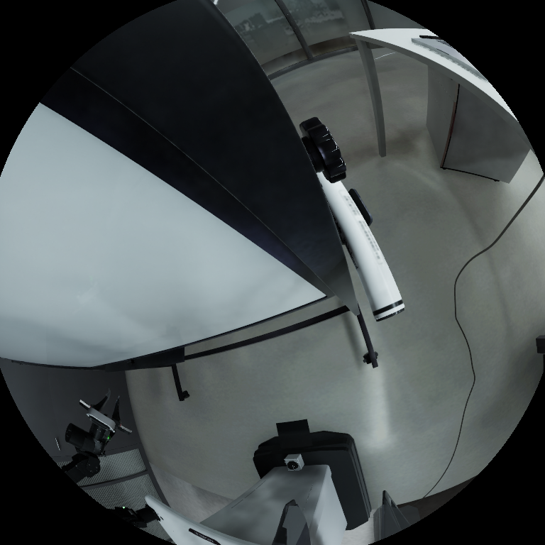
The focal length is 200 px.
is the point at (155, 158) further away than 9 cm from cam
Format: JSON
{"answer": false}
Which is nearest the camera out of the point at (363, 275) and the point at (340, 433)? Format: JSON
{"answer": "point at (363, 275)"}
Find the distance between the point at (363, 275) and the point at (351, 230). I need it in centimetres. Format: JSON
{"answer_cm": 2.2}
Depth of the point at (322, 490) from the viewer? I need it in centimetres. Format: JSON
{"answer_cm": 40.0}
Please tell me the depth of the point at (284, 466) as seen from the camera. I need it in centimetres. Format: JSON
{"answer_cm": 63.6}
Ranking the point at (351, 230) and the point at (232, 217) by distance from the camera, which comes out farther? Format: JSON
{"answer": "point at (351, 230)"}
